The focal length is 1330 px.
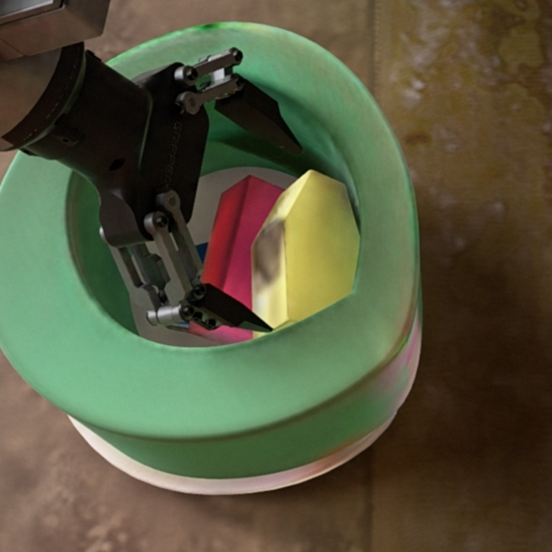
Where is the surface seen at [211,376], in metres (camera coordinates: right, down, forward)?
(-0.031, 0.049, 0.645)

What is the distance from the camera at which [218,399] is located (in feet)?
2.10

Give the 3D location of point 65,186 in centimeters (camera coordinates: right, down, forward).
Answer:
(-10.8, -4.6, 68.6)

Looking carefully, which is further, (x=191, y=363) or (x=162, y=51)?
(x=162, y=51)

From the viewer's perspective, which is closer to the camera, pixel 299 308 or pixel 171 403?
pixel 171 403

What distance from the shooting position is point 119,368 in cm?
65.0

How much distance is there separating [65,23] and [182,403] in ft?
0.71

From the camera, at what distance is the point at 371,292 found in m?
0.66

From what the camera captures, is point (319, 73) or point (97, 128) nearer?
point (97, 128)

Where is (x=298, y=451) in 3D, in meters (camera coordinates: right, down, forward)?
(0.012, 0.095, 0.723)

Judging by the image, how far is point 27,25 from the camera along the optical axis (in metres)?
0.50

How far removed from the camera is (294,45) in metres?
0.70

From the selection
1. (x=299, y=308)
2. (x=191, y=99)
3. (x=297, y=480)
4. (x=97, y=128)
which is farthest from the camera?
(x=297, y=480)

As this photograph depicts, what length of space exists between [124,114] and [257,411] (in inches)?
6.15

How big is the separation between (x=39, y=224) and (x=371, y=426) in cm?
22.1

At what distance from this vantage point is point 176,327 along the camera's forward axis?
0.79m

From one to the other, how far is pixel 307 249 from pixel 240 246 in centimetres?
5.4

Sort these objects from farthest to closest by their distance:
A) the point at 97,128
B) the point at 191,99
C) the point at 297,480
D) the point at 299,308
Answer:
the point at 297,480 > the point at 299,308 > the point at 191,99 > the point at 97,128

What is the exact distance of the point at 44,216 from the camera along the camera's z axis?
0.68 meters

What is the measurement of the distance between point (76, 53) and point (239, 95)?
5.35 inches

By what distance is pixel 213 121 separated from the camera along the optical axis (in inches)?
29.84

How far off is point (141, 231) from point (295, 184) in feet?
0.51

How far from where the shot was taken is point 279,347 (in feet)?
2.13
